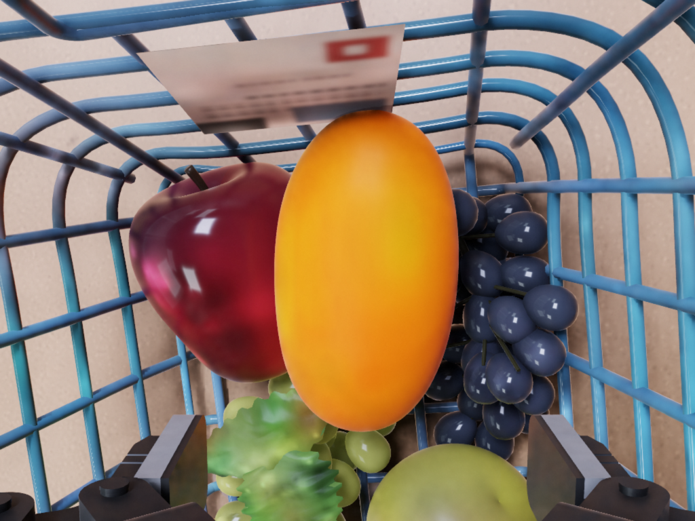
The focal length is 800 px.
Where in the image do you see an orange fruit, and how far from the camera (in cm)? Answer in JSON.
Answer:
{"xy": [366, 211], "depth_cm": 22.9}

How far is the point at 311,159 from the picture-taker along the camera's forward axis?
0.782 feet

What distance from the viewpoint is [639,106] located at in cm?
31.3

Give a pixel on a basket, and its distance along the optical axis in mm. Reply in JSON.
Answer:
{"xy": [332, 80], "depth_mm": 215}

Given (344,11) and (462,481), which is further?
(462,481)

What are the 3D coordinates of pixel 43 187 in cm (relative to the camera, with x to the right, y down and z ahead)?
(-13.2, -3.2, 34.7)

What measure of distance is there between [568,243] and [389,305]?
11.9cm

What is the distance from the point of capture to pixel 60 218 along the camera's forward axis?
10.81 inches

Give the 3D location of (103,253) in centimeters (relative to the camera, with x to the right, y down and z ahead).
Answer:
(-10.6, -0.3, 34.8)

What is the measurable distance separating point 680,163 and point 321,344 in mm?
114

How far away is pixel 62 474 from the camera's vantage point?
0.366 metres

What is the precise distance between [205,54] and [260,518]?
0.586 feet

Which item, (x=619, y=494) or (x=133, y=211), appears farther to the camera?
(x=133, y=211)

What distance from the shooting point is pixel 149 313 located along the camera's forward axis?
0.350 metres

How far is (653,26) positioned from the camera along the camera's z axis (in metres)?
0.169

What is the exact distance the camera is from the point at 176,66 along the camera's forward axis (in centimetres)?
20.1

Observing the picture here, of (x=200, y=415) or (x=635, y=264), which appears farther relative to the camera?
(x=635, y=264)

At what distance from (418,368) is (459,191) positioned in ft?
0.193

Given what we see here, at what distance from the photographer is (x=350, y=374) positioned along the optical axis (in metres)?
0.247
